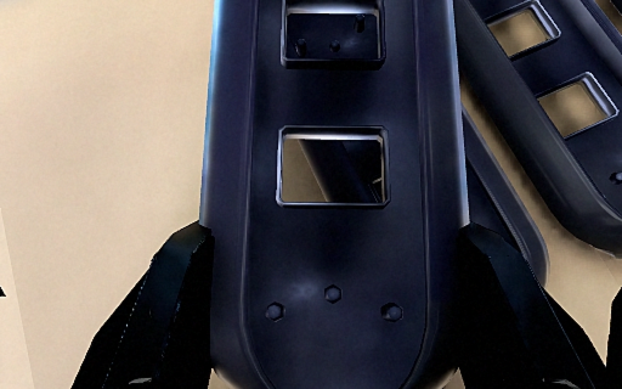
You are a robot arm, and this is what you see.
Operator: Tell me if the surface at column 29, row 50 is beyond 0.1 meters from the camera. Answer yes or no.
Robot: yes
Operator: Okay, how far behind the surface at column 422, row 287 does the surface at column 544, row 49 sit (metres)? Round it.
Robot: approx. 0.07 meters
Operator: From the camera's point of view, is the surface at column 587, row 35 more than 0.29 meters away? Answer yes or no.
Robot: no
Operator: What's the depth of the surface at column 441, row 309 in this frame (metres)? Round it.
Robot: approx. 0.09 meters
